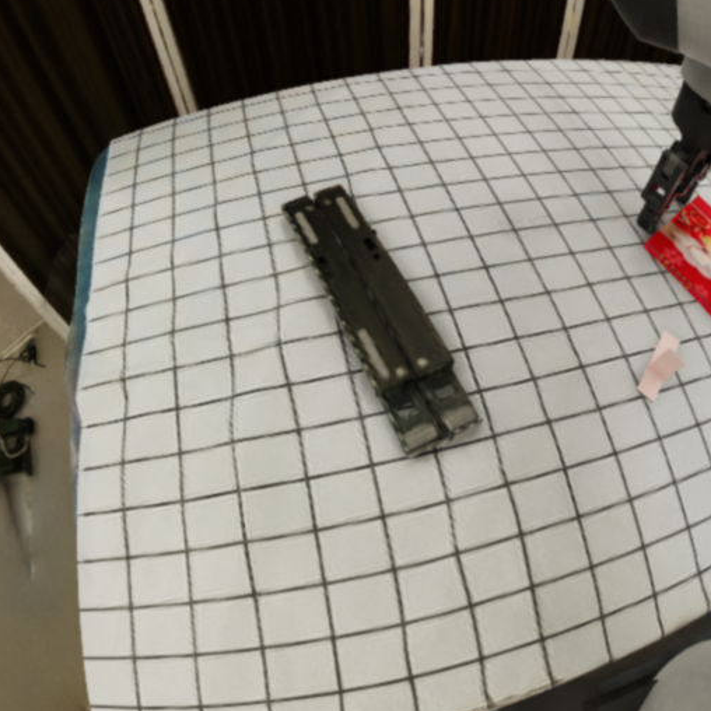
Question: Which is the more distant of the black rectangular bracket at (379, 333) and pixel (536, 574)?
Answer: The black rectangular bracket at (379, 333).

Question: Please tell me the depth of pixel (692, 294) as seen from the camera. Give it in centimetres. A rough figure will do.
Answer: 41 cm.

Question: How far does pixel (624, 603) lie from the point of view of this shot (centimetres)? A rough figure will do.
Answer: 28 cm.

